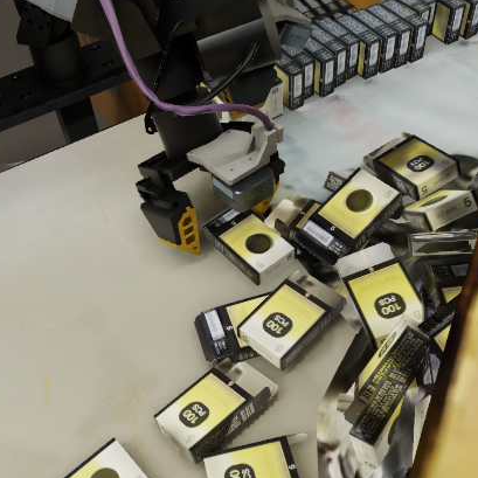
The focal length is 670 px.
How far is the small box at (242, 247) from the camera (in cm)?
65.7
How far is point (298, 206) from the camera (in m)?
0.670
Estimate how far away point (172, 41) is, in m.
0.566
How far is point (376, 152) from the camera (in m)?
0.700
